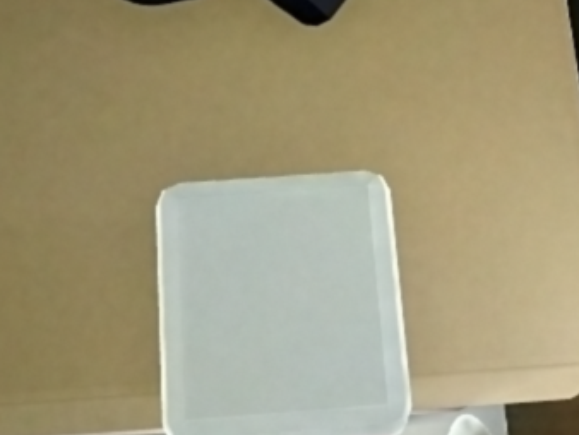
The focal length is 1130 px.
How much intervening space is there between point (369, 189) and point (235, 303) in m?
0.030

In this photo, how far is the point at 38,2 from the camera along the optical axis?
0.732 ft

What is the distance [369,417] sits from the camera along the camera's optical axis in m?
0.178

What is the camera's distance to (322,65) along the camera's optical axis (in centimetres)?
21.8

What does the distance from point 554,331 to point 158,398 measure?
71mm

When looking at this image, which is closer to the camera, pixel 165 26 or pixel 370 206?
pixel 370 206

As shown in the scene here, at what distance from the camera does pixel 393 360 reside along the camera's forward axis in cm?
18.1

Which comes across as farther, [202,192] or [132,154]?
[132,154]

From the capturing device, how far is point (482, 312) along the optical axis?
0.660 feet

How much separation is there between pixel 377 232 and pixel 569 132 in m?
0.049

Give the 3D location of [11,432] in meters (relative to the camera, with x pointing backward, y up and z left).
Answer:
(-0.226, -0.042, 0.055)

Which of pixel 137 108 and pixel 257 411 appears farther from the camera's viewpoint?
pixel 137 108

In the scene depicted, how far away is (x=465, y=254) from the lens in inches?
8.06

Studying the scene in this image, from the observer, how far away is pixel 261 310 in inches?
7.21

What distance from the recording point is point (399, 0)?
0.728 feet

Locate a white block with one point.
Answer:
(240, 312)

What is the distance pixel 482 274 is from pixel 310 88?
0.048m

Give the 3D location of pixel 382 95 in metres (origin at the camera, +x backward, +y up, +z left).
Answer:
(-0.215, 0.023, -0.018)
